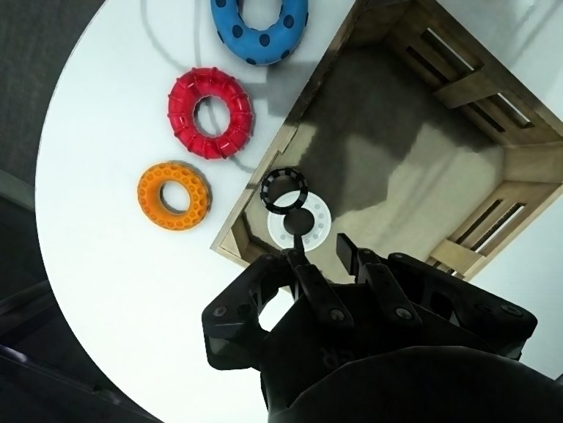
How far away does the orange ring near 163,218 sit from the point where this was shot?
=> about 22.2 cm
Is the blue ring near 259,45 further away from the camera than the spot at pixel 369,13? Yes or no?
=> yes
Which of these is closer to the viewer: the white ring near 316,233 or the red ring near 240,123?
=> the red ring
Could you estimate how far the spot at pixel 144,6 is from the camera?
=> about 18.6 cm
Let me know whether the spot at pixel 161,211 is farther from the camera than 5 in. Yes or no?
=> yes
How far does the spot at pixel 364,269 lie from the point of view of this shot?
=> about 10.1 cm
